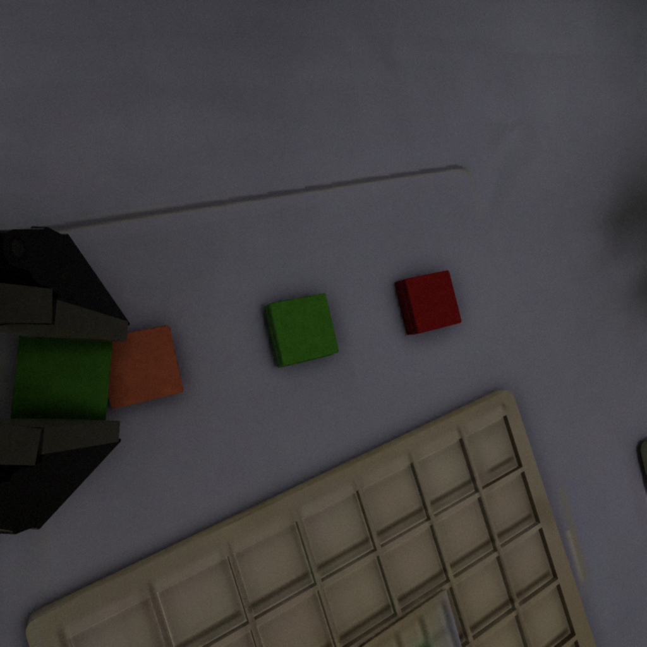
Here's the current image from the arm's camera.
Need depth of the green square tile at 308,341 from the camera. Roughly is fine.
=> 22 cm
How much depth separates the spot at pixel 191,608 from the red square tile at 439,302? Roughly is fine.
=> 6 cm
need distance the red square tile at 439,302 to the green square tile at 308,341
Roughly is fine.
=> 7 cm
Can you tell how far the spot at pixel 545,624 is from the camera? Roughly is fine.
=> 25 cm
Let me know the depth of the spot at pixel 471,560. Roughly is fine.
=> 24 cm
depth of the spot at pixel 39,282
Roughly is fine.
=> 12 cm
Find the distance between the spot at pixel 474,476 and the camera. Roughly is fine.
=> 24 cm
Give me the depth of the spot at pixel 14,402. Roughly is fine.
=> 15 cm
